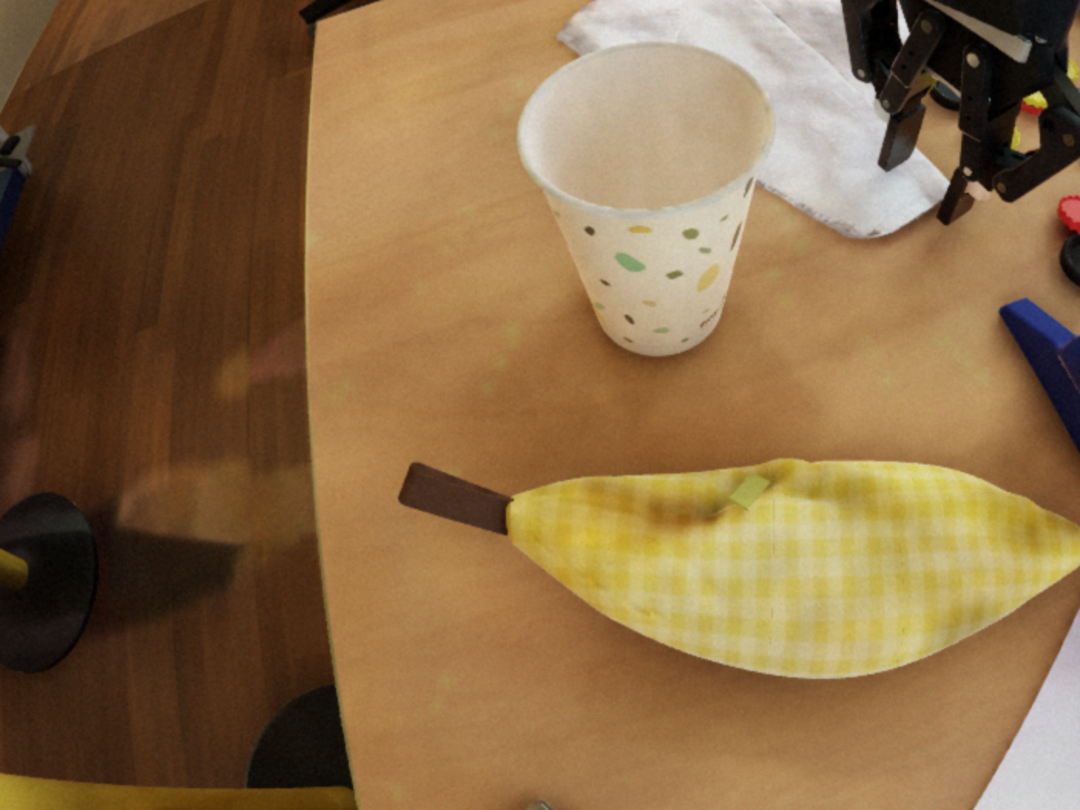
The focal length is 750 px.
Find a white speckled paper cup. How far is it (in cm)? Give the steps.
Location: (630, 151)
Edges: (606, 48), (725, 295)
Size in pixels = √((725 − 606)² + (295 − 48)²) = 274 px
Physical size ≈ 10.8 cm
Depth = focal length × physical size ÷ size in pixels = 750 × 10.8 ÷ 274 = 29.6 cm
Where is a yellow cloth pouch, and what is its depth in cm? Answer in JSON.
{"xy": [786, 568], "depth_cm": 22.2}
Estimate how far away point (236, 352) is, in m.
1.267
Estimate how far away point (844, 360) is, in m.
0.312
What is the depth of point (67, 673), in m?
0.955
